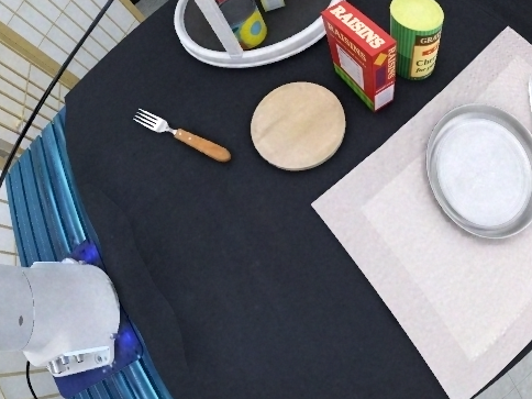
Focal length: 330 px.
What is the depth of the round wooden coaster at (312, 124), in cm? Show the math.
True size ≈ 12.4 cm
Edges: (250, 126), (345, 126)
Size in pixels = 345 − 250 = 95 px
Distance from the camera = focal length × true size / size in pixels = 330 × 12.4 / 95 = 43.1 cm
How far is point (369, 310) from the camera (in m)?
0.321
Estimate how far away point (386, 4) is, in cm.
40.8
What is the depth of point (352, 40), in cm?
28.4
